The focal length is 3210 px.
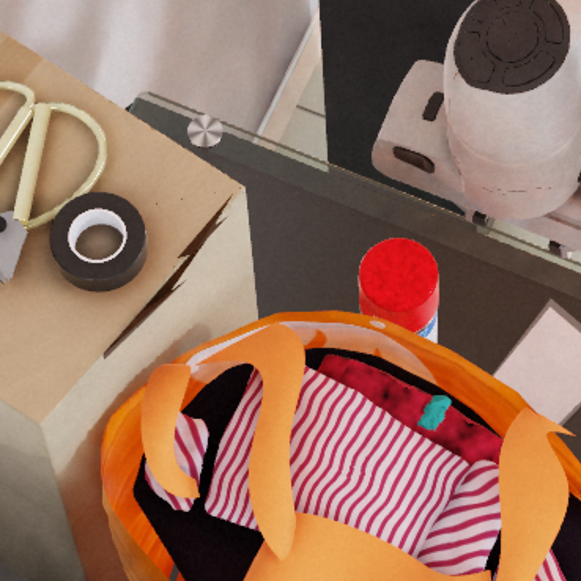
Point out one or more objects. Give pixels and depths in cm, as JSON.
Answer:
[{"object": "black tape roll", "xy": [88, 276], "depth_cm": 176.9}]

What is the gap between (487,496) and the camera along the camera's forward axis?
5.961 feet

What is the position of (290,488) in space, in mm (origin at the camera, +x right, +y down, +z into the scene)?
(0, 111, 1803)

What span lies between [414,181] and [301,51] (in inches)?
28.82

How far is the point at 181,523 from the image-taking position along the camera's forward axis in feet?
6.09

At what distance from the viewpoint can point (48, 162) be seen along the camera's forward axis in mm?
1816

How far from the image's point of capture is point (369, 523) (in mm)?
1809

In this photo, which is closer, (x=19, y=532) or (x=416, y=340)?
(x=416, y=340)

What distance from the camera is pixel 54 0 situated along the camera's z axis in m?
2.11

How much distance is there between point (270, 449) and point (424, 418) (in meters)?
0.10

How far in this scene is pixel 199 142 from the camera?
89.79 inches

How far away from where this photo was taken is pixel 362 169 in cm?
276.5

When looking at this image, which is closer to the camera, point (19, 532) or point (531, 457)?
point (531, 457)

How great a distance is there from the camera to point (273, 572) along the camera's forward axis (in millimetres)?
1792

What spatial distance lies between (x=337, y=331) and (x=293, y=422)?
0.09 m

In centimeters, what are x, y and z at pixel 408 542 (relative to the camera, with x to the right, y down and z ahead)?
(6.6, 14.2, 180.7)

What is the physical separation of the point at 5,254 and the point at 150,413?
12.7cm
